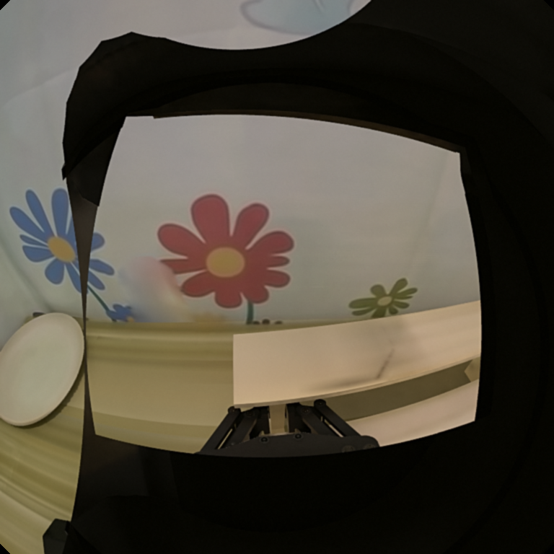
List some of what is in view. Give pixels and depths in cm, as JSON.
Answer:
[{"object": "cream plate", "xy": [31, 381], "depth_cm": 25.2}]

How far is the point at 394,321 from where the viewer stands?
0.590ft

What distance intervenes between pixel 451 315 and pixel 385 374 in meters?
0.090

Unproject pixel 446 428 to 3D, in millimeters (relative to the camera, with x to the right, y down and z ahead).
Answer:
(122, 109, 141)

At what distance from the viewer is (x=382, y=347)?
0.160m

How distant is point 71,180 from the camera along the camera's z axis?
12 millimetres

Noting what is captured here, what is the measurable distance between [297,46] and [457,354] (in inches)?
7.70

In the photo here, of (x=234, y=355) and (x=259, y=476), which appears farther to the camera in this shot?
(x=234, y=355)

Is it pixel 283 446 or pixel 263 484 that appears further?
pixel 283 446

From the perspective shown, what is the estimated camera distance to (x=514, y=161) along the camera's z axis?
12 mm

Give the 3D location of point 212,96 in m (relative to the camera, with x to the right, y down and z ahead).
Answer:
(-0.004, -0.012, 0.014)

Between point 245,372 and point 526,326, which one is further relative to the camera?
point 245,372

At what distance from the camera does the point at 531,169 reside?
12 millimetres

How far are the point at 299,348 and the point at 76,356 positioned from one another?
0.335 metres

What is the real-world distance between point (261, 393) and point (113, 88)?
145 millimetres

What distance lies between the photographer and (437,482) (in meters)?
0.011

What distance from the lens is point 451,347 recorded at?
15.4cm

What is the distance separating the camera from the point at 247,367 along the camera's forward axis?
15.0 cm
